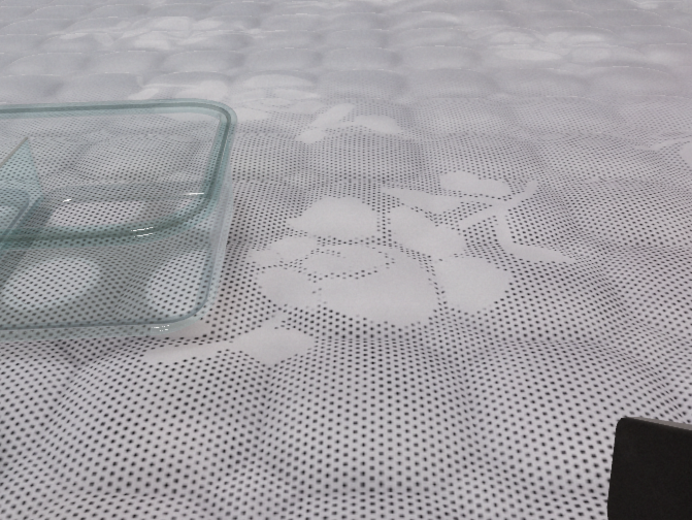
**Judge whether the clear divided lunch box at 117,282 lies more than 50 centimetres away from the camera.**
No

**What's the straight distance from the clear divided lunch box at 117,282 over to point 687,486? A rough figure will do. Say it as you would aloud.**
Twenty centimetres

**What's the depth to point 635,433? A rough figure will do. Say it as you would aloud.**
Seven centimetres

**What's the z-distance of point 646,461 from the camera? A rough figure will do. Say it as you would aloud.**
Seven centimetres

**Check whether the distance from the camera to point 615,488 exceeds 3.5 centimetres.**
Yes

